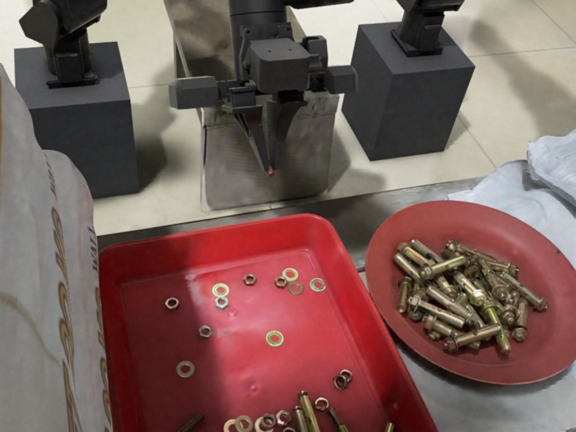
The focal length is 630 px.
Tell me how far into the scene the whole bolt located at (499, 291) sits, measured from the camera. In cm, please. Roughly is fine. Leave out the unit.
60
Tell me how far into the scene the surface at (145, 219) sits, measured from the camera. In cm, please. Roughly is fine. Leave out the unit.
91
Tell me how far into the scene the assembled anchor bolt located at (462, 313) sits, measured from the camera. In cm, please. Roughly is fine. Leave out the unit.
59
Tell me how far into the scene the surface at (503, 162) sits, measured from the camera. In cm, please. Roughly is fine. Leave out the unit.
109
